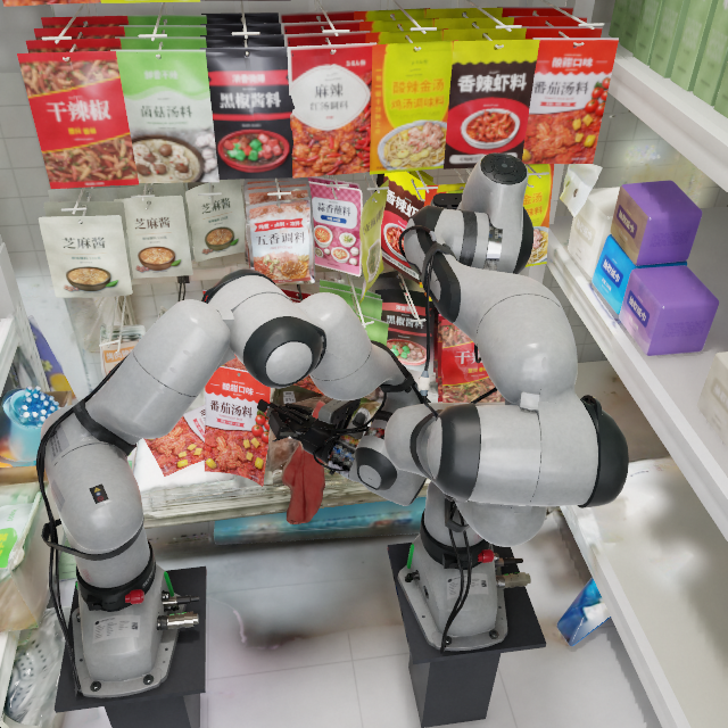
Looking through the camera, the sesame dip packet at 162,239 is about 1.48 meters away.
The spice packet at 287,234 appears at a camera distance of 1.46 meters.
Between the spot at 72,196 and the spot at 411,439, the more distant from the lens is the spot at 72,196.
The vector from the sesame dip packet at 162,239 to the spice packet at 287,234 has a length of 0.24 meters.
The distance from the camera to the spot at 323,127 is 1.30 meters.
The camera depth at the spot at 209,126 is 1.28 meters.
